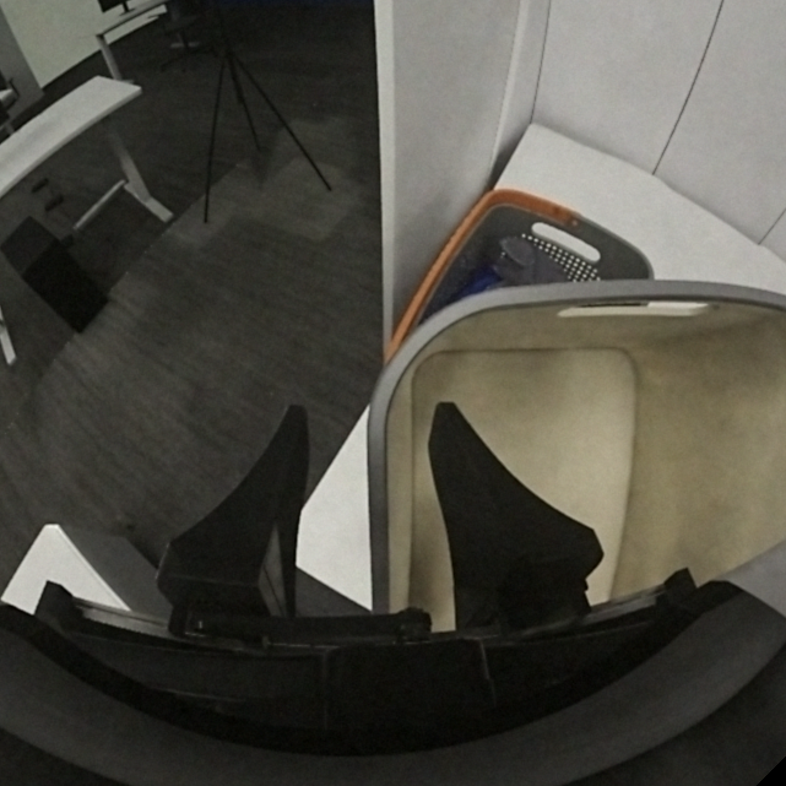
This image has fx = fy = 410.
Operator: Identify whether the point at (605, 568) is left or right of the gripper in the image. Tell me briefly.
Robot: I'd say right.
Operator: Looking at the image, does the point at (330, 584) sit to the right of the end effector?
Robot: No
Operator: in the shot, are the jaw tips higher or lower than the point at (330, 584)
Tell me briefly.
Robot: In the shot, the jaw tips appear higher than the point at (330, 584).
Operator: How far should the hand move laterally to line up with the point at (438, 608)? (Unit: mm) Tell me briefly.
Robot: 80 mm to the right, approximately.
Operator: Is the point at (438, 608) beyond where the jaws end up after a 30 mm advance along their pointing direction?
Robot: Yes
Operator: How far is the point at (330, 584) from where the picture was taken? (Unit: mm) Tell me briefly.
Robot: About 472 mm.
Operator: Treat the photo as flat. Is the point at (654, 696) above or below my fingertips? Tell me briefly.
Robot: In the photo, the point at (654, 696) is below the fingertips.
